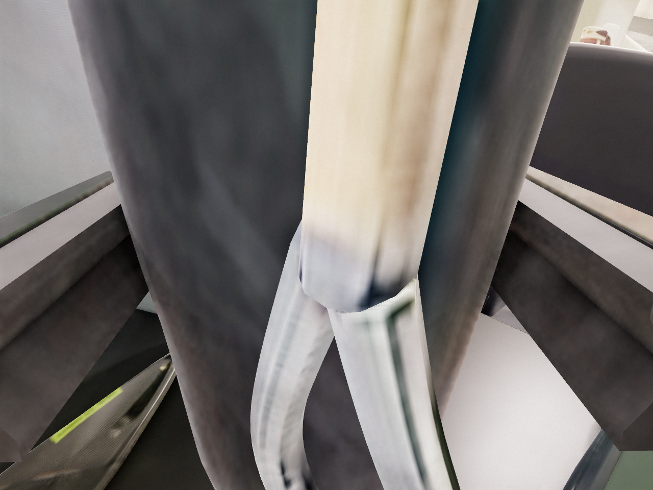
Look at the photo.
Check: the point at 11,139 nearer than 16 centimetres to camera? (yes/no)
no
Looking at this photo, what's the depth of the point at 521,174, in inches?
around 2.8 inches
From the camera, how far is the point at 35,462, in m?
around 0.264 metres
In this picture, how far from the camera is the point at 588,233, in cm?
around 6.8 centimetres
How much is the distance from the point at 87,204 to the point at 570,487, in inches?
around 9.5 inches
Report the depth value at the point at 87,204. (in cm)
around 8.5 centimetres
